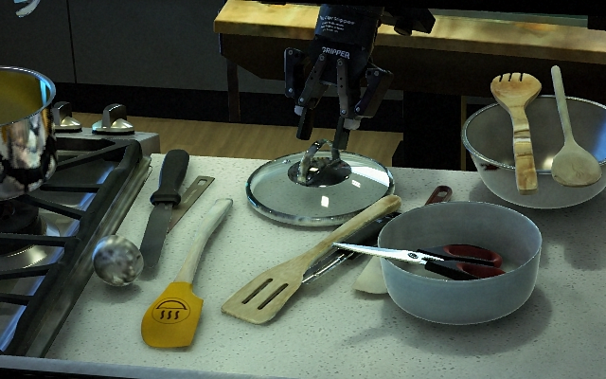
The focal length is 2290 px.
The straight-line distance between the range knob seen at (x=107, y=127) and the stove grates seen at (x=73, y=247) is 0.32 m.
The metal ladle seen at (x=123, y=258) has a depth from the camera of 2.51 m.
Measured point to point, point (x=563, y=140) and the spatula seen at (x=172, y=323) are 0.58 m apart.
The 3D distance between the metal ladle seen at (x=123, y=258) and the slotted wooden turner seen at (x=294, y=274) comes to 0.19 m.
